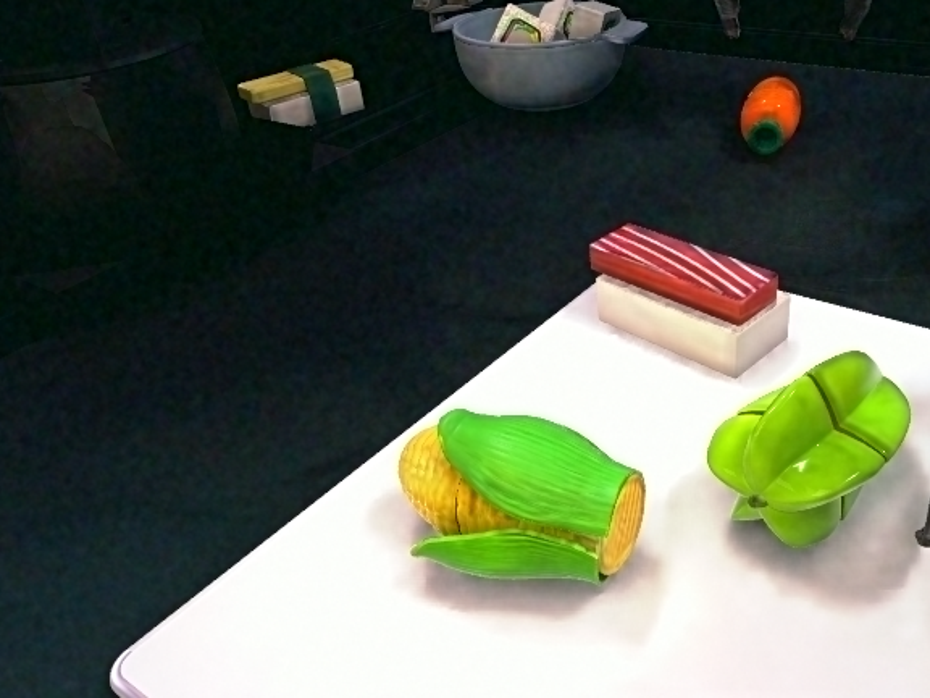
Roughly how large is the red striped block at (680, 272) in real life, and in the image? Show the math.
Physical size ≈ 7.7 cm
Endpoints: (592, 243), (770, 303)
Size in the image = √((770 − 592)² + (303 − 243)²) = 188 px
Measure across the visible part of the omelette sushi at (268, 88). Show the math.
Physical size ≈ 4.6 cm
Endpoints: (239, 96), (303, 79)
Size in the image = √((303 − 239)² + (96 − 79)²) = 66 px
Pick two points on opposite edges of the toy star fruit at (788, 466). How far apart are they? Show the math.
Physical size ≈ 4.3 cm
Endpoints: (740, 415), (839, 521)
Size in the image = √((839 − 740)² + (521 − 415)²) = 145 px
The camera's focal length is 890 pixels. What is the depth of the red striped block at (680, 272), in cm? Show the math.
Distance = focal length × physical size ÷ size in the image = 890 × 7.7 ÷ 188 = 36.5 cm
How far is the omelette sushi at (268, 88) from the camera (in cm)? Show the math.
Distance = focal length × physical size ÷ size in the image = 890 × 4.6 ÷ 66 = 62.0 cm
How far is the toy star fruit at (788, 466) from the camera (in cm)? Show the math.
Distance = focal length × physical size ÷ size in the image = 890 × 4.3 ÷ 145 = 26.4 cm
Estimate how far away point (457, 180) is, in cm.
53.1
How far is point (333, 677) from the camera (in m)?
0.235
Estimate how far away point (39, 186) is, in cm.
42.3
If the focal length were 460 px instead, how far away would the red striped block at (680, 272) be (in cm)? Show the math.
Distance = focal length × physical size ÷ size in the image = 460 × 7.7 ÷ 188 = 18.8 cm
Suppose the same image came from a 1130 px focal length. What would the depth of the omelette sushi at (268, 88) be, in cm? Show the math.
Distance = focal length × physical size ÷ size in the image = 1130 × 4.6 ÷ 66 = 78.8 cm
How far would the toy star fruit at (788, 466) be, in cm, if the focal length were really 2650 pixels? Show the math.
Distance = focal length × physical size ÷ size in the image = 2650 × 4.3 ÷ 145 = 78.6 cm
